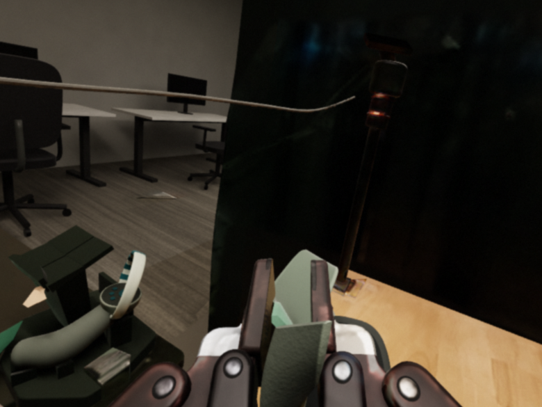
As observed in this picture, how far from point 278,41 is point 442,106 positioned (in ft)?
1.216

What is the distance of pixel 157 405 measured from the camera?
0.083 m

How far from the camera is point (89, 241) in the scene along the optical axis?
0.475m

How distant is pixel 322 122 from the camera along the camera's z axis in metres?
0.674

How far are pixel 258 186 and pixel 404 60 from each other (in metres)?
0.426

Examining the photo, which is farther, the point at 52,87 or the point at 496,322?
the point at 496,322

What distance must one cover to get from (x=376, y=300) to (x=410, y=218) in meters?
0.184

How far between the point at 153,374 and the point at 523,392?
56.1 cm

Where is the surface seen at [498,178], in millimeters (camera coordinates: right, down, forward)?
(418, -47, 508)

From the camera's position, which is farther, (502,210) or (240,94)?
(240,94)

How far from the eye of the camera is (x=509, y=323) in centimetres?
55.8

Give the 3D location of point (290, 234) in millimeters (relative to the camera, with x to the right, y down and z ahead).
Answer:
(53, 73, 752)

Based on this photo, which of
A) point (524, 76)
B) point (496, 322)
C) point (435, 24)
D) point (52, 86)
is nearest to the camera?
point (52, 86)

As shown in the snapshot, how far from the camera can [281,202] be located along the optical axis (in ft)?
2.440

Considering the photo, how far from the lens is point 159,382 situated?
0.286ft

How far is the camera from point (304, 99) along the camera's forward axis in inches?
26.74

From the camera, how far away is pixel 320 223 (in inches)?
28.11
